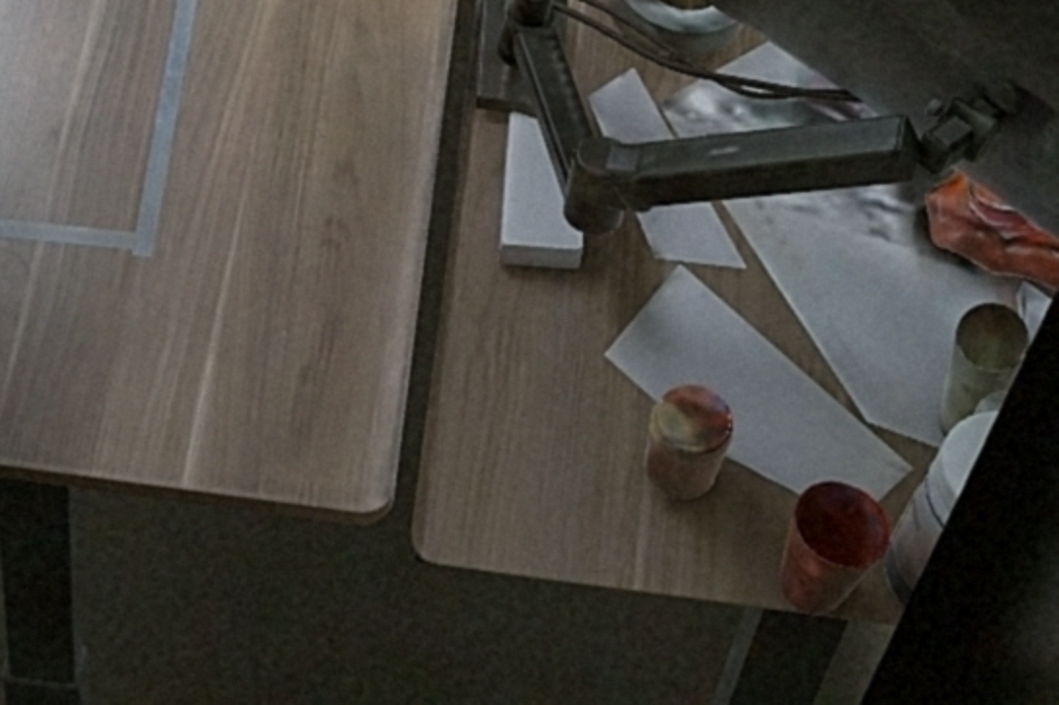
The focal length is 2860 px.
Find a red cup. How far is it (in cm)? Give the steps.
Location: (838, 540)
Opposite edges: (793, 516), (862, 578)
Size in pixels = √((862 - 793)² + (578 - 516)²) = 93 px
Physical size ≈ 7.6 cm
Depth = focal length · physical size / size in pixels = 2860 · 7.6 / 93 = 233.7 cm
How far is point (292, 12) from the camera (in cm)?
276.6
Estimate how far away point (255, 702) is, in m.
3.248
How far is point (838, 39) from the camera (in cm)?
254.7
